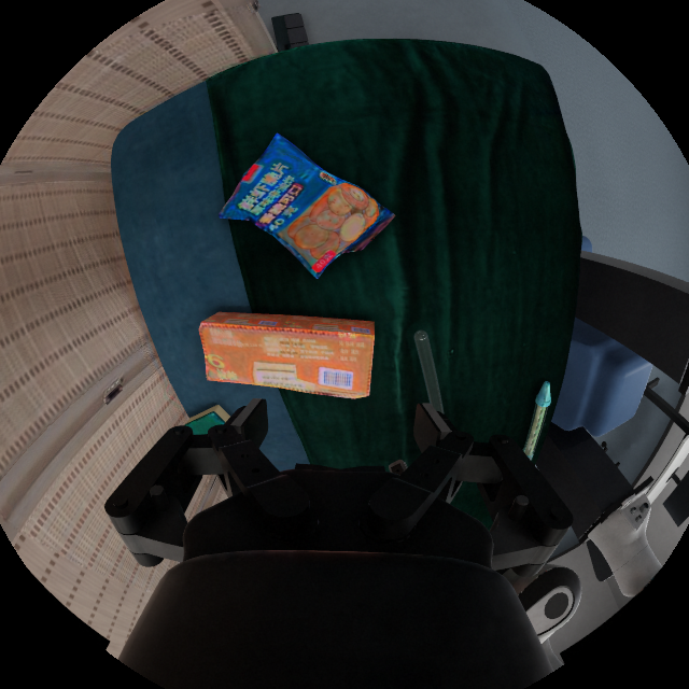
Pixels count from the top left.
| depth of the blue snack bag at (280, 182) | 0.241 meters |
| line length the toy water pump at (535, 433) to the orange cardboard box at (281, 341) | 0.484 meters |
| viewer distance to the surface at (283, 194) | 0.245 meters |
| distance from camera to the orange cardboard box at (281, 341) | 0.311 meters |
